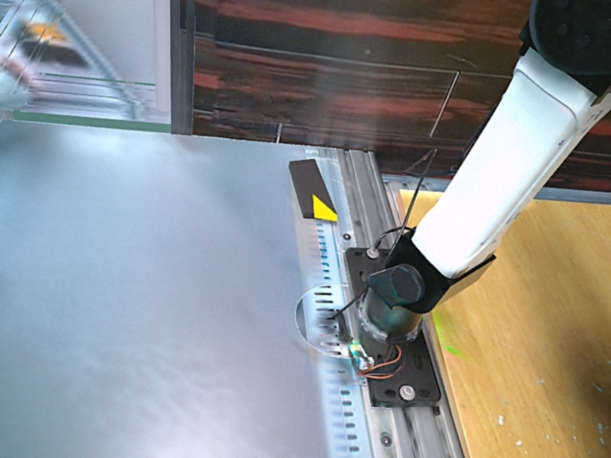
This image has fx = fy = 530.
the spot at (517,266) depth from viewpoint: 70 cm
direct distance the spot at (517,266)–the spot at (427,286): 29 cm
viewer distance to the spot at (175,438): 46 cm
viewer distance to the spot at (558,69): 30 cm
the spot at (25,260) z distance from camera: 56 cm
